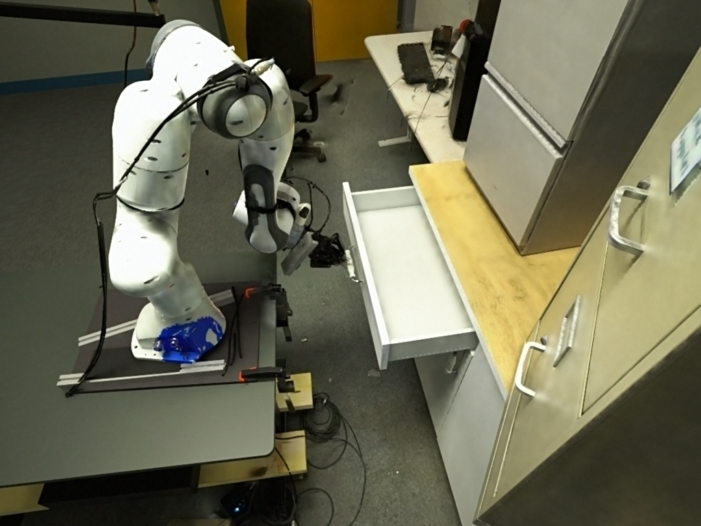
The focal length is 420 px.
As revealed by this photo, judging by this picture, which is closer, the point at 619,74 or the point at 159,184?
the point at 159,184

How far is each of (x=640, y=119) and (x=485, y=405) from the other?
0.715 m

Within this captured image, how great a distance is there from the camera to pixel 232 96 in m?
0.573

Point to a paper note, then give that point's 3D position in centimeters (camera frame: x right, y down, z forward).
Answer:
(690, 148), at (27.8, -9.4, 34.0)

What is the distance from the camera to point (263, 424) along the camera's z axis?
3.040 ft

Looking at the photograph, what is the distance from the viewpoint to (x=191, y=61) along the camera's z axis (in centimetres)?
58.9

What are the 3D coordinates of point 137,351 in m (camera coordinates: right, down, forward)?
(-0.510, 0.213, 0.997)

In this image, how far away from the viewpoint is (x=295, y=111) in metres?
2.423

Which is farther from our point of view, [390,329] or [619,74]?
[390,329]

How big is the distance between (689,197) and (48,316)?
1.359 m

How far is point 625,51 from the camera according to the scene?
2.309 ft

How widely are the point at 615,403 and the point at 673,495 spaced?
13.5cm

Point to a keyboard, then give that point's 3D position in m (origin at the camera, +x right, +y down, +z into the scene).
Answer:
(413, 70), at (0.333, -1.013, 2.184)

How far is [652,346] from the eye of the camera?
0.289 metres

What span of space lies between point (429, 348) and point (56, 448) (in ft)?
2.838

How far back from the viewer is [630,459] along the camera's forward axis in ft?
1.183

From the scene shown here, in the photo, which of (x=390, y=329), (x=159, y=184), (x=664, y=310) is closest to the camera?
(x=664, y=310)

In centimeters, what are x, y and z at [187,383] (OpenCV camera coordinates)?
(-38.5, 28.3, 98.0)

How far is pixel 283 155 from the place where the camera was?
0.797 metres
